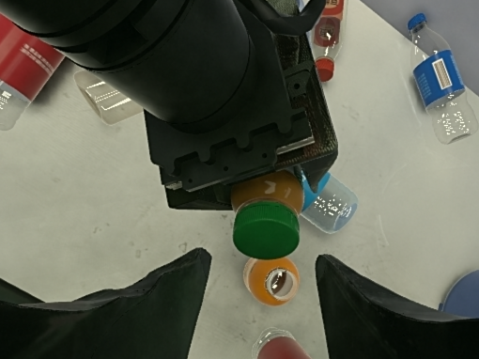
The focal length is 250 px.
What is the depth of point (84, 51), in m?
0.071
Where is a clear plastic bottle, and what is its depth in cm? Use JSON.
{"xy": [437, 87], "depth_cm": 43.8}
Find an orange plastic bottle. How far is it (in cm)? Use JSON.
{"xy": [279, 284], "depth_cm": 38.4}
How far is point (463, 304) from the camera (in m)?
0.398
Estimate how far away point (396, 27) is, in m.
0.504
